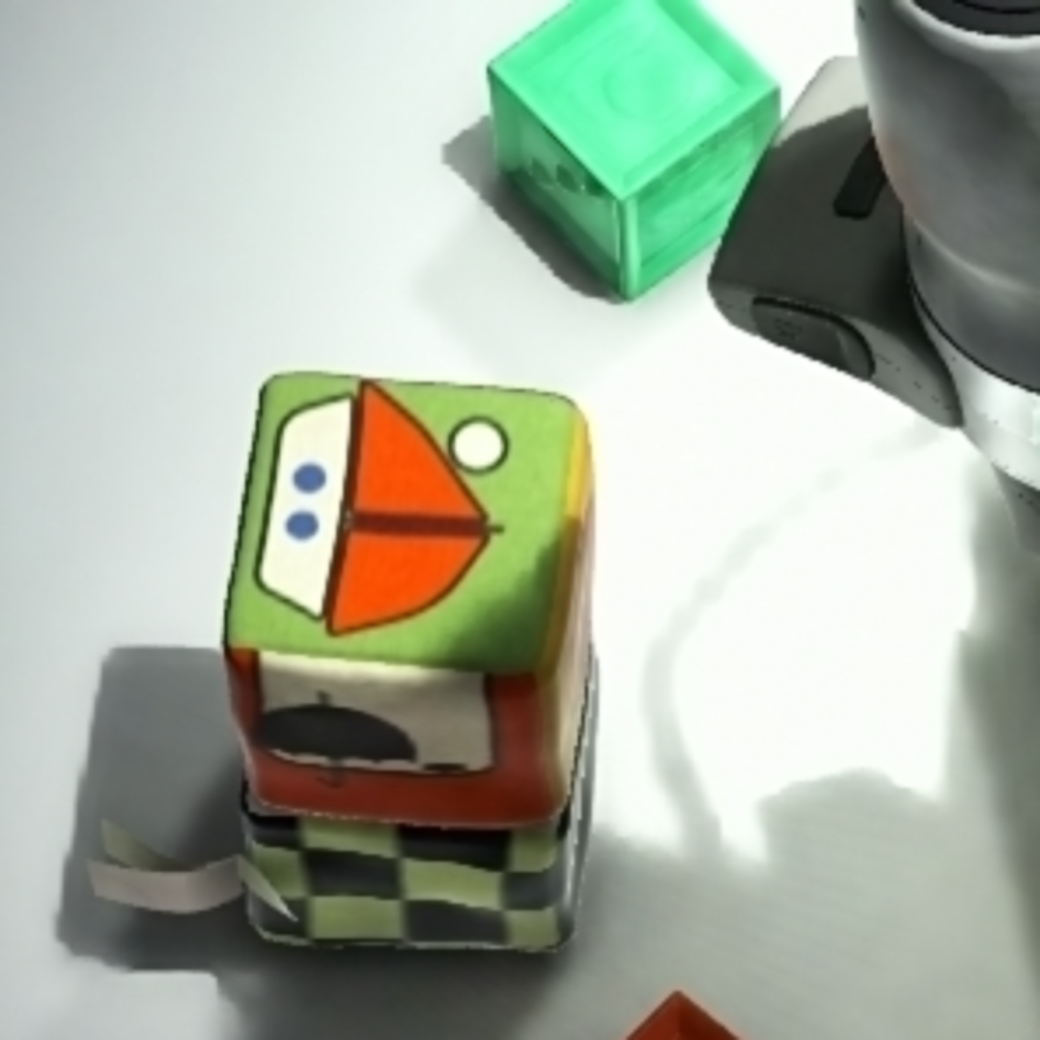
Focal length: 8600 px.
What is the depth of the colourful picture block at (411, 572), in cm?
210.1
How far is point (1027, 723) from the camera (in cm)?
216.5
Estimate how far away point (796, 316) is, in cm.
180.4
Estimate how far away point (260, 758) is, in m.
2.037
